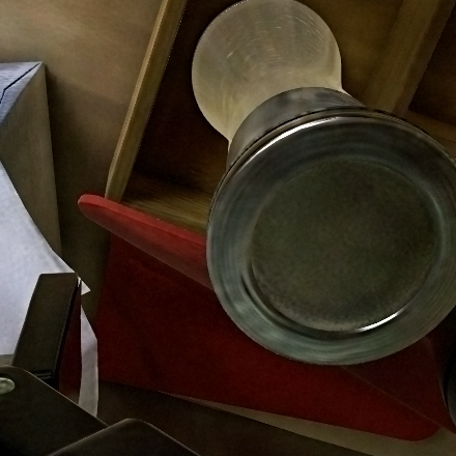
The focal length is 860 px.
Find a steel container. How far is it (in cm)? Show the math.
Position in the image: (360, 200)
Edge pixels: (211, 280), (389, 112)
Size in pixels = √((389 − 211)² + (280 − 112)²) = 245 px
Real size ≈ 5.5 cm
Distance = focal length × real size / size in pixels = 860 × 5.5 / 245 = 19.3 cm
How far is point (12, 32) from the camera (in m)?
0.373
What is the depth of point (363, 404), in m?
0.446
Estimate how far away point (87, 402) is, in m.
0.245
